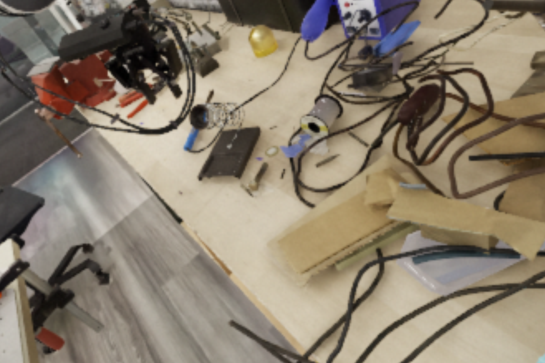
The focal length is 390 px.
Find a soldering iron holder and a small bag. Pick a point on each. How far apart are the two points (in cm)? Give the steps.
Soldering iron holder: at (239, 146), depth ~ 71.5 cm
Small bag: at (431, 267), depth ~ 42.0 cm
Offset in the image plane ~ 25.1 cm
Depth offset = 71.5 - 42.0 = 29.5 cm
Total distance = sqrt(offset in the image plane**2 + depth offset**2) = sqrt(25.1**2 + 29.5**2) = 38.7 cm
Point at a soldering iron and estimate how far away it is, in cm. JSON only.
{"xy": [525, 4], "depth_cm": 43.6}
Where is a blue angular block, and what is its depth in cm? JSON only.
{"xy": [386, 47], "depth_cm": 73.8}
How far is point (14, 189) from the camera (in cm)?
202.2
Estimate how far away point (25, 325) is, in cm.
66.1
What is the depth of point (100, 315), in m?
1.853
